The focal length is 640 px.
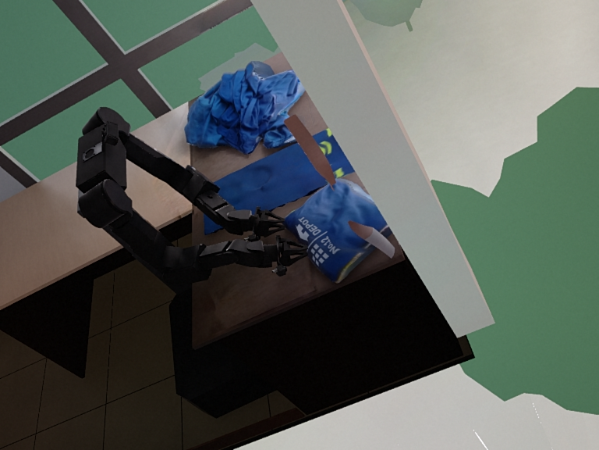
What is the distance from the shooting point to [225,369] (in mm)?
2684

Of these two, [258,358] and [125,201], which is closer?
[125,201]

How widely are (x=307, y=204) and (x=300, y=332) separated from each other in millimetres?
444

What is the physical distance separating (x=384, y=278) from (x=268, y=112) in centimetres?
92.7

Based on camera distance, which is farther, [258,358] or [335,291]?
[258,358]

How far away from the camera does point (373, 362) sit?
2.441 meters

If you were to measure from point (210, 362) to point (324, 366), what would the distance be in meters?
0.581

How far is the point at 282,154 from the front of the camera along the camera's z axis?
8.226 feet

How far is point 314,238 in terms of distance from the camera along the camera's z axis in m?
2.114

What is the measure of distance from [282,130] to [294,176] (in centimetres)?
27.5

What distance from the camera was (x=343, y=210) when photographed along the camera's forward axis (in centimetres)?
213.6

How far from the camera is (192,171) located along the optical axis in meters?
2.401

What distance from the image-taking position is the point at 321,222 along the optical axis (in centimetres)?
215.4

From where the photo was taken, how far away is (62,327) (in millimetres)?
3404

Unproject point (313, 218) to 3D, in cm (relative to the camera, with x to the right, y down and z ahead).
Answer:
(4.6, -2.2, 217.6)

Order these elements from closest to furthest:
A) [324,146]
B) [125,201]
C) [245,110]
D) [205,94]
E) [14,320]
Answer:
[125,201], [324,146], [245,110], [205,94], [14,320]

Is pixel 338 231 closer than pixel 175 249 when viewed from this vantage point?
Yes

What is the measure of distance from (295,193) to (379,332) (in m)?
0.585

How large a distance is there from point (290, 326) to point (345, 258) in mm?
345

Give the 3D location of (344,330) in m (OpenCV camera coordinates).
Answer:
(0.158, 0.372, 2.259)

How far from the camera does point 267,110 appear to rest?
8.609ft

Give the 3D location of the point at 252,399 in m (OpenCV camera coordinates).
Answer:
(-0.204, 0.753, 2.775)

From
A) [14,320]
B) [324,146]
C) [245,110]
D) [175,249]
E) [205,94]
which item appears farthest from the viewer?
[14,320]
